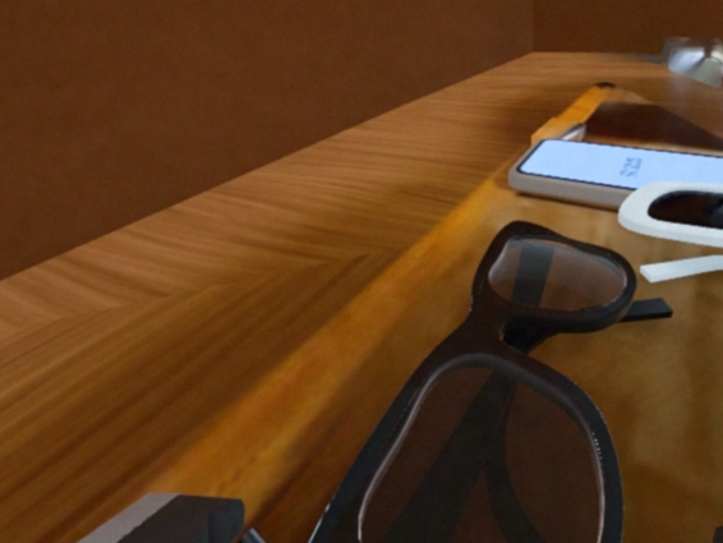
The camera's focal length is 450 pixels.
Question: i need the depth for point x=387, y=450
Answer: 108 mm

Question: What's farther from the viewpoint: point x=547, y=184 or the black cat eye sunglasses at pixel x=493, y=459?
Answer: point x=547, y=184

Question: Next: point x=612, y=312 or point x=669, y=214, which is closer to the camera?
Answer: point x=612, y=312

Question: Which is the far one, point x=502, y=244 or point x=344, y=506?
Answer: point x=502, y=244

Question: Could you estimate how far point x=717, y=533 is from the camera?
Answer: 66 mm

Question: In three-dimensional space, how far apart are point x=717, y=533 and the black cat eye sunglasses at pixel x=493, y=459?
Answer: 44 mm

